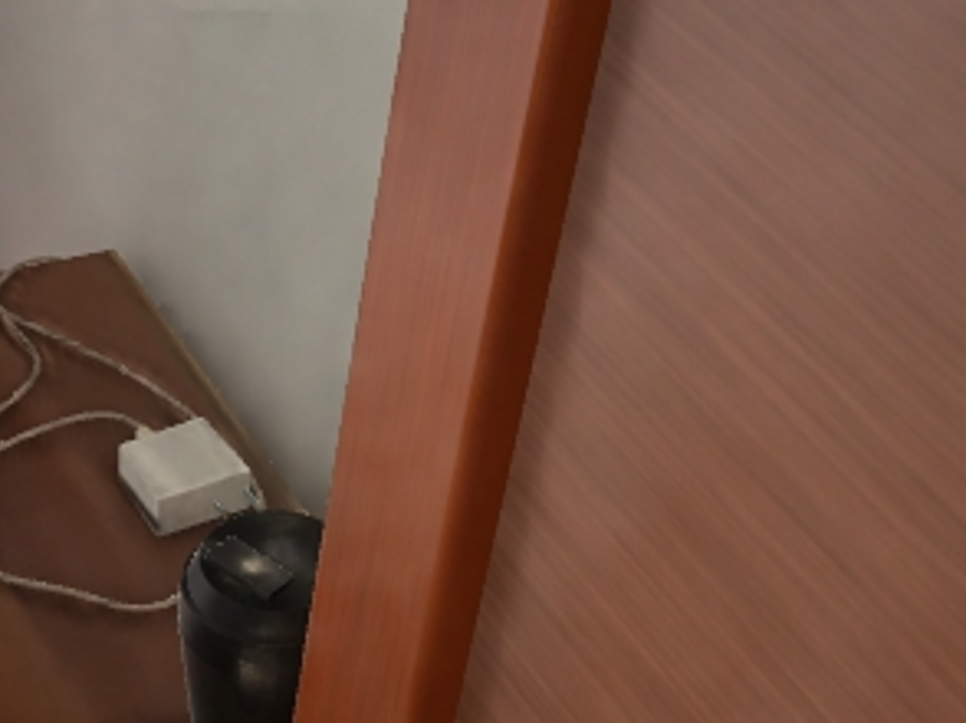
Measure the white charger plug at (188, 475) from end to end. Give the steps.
Physical span: about 6.6 cm
Edges: (128, 496), (239, 459)
Span in the image = sqrt((239 - 128)^2 + (496 - 459)^2) = 117 px
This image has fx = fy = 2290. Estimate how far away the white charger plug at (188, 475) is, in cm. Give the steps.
Distance from the camera = focal length * physical span / span in the image = 2290 * 6.6 / 117 = 129.2 cm
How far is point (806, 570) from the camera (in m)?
0.67
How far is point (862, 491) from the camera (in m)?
0.64
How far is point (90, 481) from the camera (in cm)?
129.3
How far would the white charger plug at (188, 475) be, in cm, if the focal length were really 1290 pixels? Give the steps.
Distance from the camera = focal length * physical span / span in the image = 1290 * 6.6 / 117 = 72.8 cm
